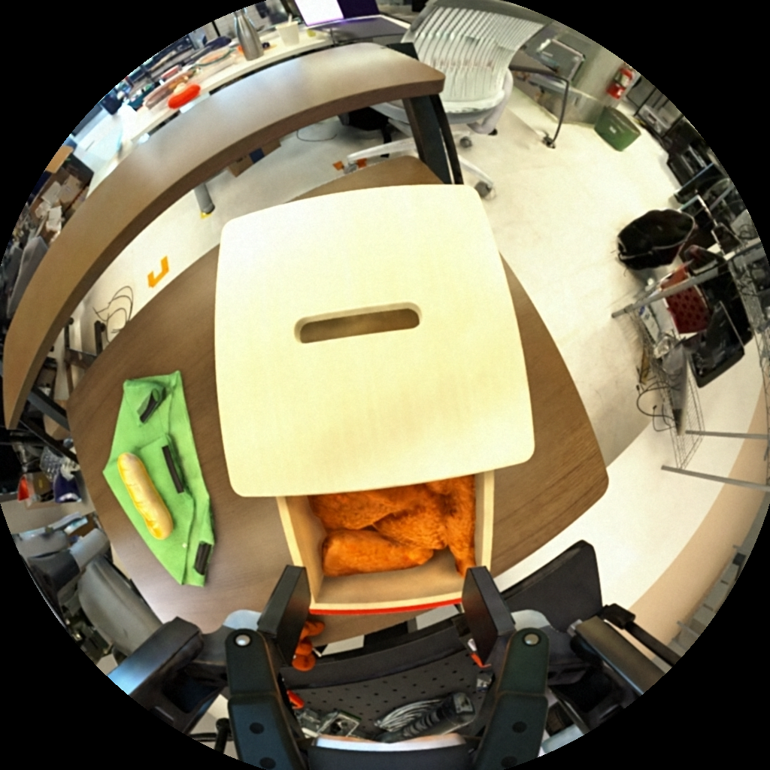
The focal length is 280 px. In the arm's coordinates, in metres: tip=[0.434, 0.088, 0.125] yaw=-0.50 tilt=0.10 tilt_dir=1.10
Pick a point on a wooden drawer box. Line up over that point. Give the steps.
Wooden drawer box: at (324, 345)
Going straight down, the gripper lands at: (386, 519)
Error right in the image ≈ -0.026 m
Error up in the image ≈ 0.099 m
Image right, in the arm's axes = (cos(yaw), sin(yaw)) = (cos(-0.50), sin(-0.50)) = (0.878, -0.479)
Image up, in the arm's axes = (-sin(yaw), cos(yaw)) = (0.479, 0.878)
Move = error right × image right + error up × image up = -0.026 × (0.878, -0.479) + 0.099 × (0.479, 0.878) = (0.025, 0.099) m
New position = tip + move = (0.434, 0.088) + (0.025, 0.099) = (0.459, 0.187) m
Length of the move = √(0.025² + 0.099²) = 0.102 m
Lined up before moving (within 0.02 m)? 0.102 ≥ 0.02, so no
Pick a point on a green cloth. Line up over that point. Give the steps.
Green cloth: at (151, 419)
Going straight down, the gripper lands at: (386, 519)
Error right in the image ≈ -0.250 m
Error up in the image ≈ 0.053 m
Image right, in the arm's axes = (cos(yaw), sin(yaw)) = (cos(-0.50), sin(-0.50)) = (0.878, -0.479)
Image up, in the arm's axes = (-sin(yaw), cos(yaw)) = (0.479, 0.878)
Move = error right × image right + error up × image up = -0.250 × (0.878, -0.479) + 0.053 × (0.479, 0.878) = (-0.194, 0.166) m
New position = tip + move = (0.434, 0.088) + (-0.194, 0.166) = (0.240, 0.254) m
Length of the move = √((-0.194)² + 0.166²) = 0.255 m
Lined up before moving (within 0.02 m)? 0.255 ≥ 0.02, so no
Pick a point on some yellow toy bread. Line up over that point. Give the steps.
Yellow toy bread: at (131, 474)
Going straight down, the gripper lands at: (386, 519)
Error right in the image ≈ -0.259 m
Error up in the image ≈ -0.003 m
Image right, in the arm's axes = (cos(yaw), sin(yaw)) = (cos(-0.50), sin(-0.50)) = (0.878, -0.479)
Image up, in the arm's axes = (-sin(yaw), cos(yaw)) = (0.479, 0.878)
Move = error right × image right + error up × image up = -0.259 × (0.878, -0.479) + (-0.003) × (0.479, 0.878) = (-0.229, 0.121) m
New position = tip + move = (0.434, 0.088) + (-0.229, 0.121) = (0.205, 0.209) m
Length of the move = √((-0.229)² + 0.121²) = 0.259 m
Lined up before moving (within 0.02 m)? 0.259 ≥ 0.02, so no
